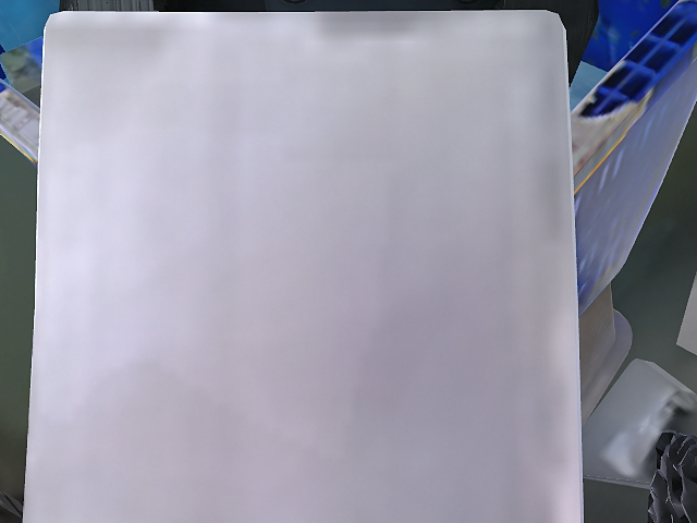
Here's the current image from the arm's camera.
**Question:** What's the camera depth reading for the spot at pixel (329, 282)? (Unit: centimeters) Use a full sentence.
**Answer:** The spot at pixel (329, 282) sits 8.7 centimeters from the camera.

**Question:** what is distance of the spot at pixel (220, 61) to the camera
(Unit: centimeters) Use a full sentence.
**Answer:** The range from the camera to the spot at pixel (220, 61) is 9.1 centimeters.

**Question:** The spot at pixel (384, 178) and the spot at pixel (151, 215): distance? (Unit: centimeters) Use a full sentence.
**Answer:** The real-world distance between the spot at pixel (384, 178) and the spot at pixel (151, 215) is approximately 2.6 centimeters.

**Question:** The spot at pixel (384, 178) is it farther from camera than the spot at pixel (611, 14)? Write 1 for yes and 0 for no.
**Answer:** 0

